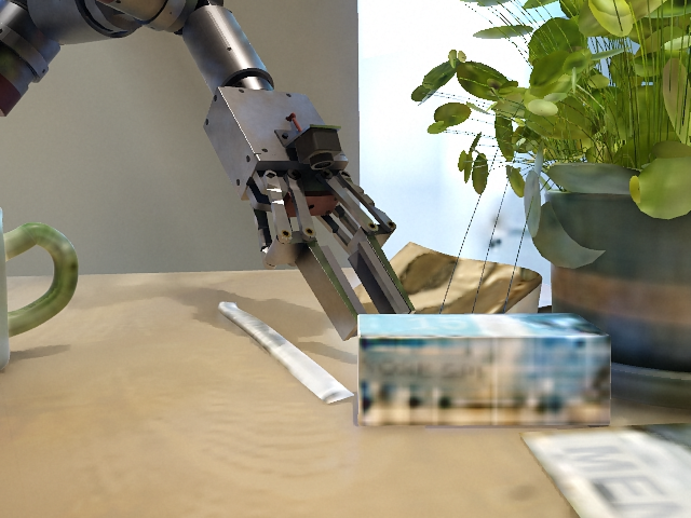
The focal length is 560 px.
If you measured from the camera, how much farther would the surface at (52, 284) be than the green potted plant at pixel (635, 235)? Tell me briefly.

by 0.095 metres

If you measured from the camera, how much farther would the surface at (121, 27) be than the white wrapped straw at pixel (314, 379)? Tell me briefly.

by 0.229 metres

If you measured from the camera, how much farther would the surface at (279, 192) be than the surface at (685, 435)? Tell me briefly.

by 0.137 metres

